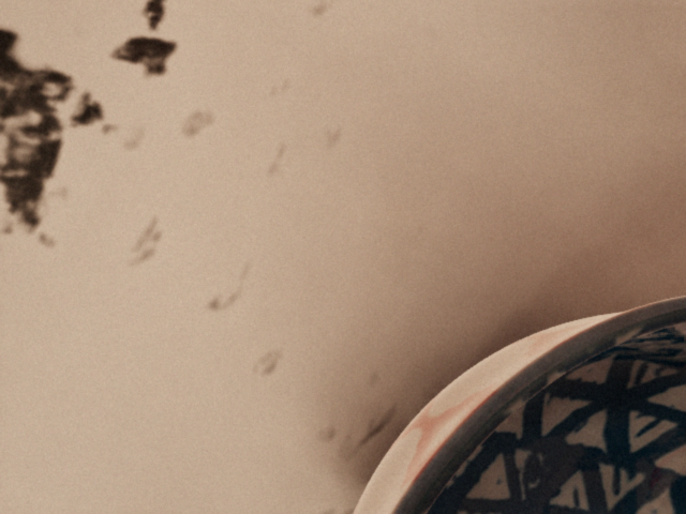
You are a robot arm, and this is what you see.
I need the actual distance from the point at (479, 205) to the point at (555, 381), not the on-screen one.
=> 4.0 cm
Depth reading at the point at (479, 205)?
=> 14.1 cm
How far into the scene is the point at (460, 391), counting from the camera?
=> 9.7 cm
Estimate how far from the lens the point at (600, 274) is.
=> 15.1 cm
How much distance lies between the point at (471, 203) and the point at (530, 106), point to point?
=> 2.5 cm
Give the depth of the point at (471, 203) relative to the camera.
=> 14.0 cm
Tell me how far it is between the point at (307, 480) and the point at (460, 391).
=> 5.2 cm
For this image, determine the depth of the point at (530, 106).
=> 14.3 cm
